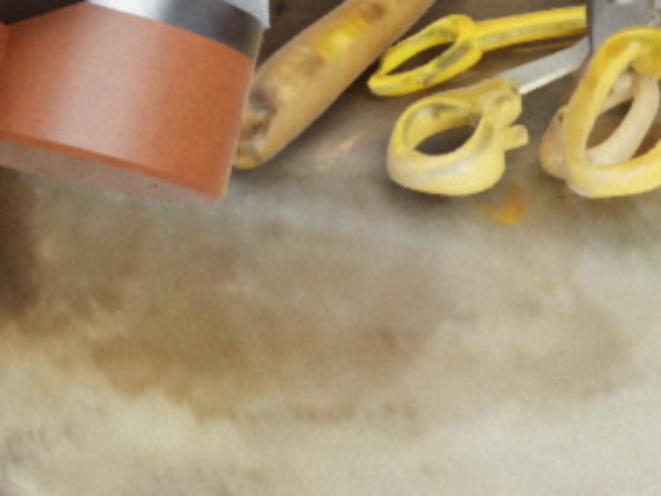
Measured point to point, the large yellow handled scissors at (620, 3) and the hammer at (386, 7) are 103 mm apart.
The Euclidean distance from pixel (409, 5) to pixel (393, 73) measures 35 mm.
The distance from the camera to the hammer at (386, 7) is 1076 mm.
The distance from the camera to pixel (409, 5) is 1089 mm.
